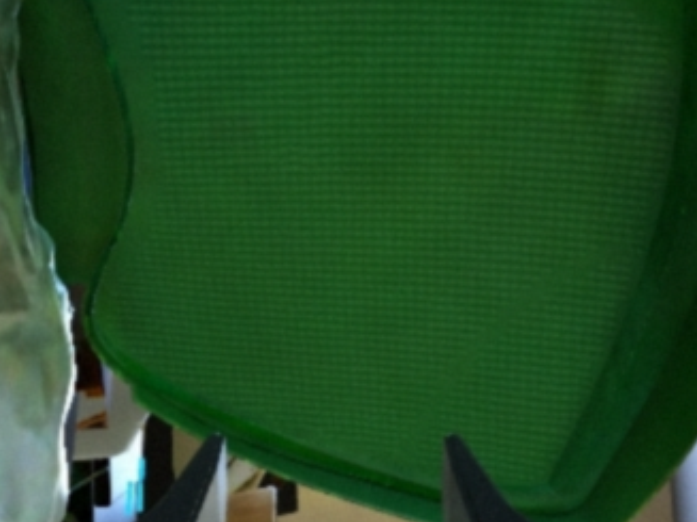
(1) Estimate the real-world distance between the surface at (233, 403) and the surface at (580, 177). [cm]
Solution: 13.7
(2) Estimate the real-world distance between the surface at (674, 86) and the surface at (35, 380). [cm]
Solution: 20.8
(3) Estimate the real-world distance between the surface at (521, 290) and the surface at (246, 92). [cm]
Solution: 10.4
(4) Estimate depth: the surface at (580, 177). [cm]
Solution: 35.1
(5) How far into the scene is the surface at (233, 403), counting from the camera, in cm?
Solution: 39.9
